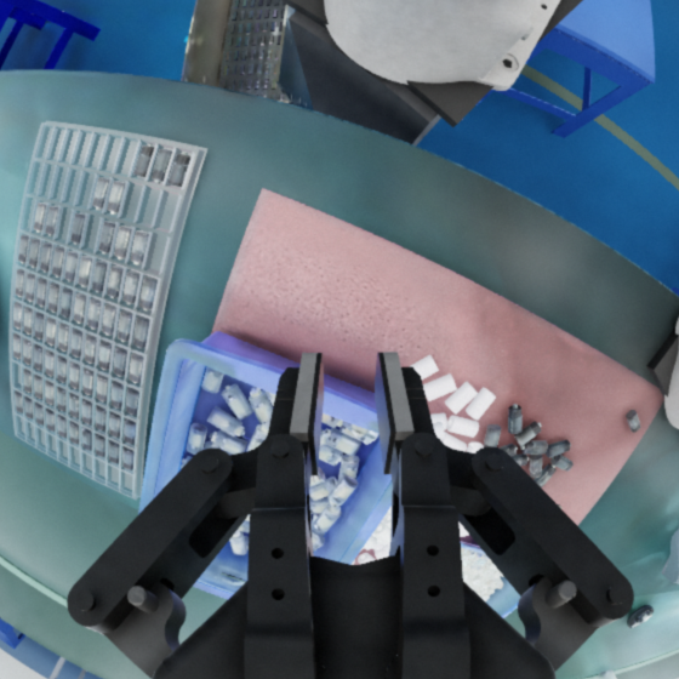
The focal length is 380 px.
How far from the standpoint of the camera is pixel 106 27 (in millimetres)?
777

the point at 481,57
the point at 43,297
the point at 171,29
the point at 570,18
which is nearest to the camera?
the point at 481,57

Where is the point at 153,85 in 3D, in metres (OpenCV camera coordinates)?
(-0.149, -0.201, 0.230)

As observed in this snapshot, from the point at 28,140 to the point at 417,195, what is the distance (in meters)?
0.359

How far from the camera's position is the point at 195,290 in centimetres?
27.8

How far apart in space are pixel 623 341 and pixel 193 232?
0.385 m

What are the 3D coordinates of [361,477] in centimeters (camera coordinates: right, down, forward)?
(1.9, 11.7, 30.8)

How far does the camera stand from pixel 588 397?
0.980ft

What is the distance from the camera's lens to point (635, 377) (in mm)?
293

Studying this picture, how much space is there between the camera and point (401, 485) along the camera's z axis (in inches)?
3.39

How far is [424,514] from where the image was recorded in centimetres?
7.5

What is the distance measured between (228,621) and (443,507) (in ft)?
0.172

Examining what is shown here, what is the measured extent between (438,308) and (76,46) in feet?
4.773

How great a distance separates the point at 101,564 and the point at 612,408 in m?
0.401

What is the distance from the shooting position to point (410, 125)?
0.275 m

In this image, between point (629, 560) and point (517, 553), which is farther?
point (629, 560)

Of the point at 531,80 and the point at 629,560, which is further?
the point at 531,80

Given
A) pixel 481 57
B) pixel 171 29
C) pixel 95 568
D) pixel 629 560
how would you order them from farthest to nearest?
pixel 171 29, pixel 629 560, pixel 481 57, pixel 95 568

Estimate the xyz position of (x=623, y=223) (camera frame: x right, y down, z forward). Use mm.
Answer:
(918, -371, 948)

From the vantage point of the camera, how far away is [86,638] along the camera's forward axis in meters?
0.474

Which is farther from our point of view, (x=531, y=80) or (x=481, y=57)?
(x=531, y=80)

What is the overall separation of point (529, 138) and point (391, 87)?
0.918 meters

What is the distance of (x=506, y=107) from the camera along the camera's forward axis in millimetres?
868
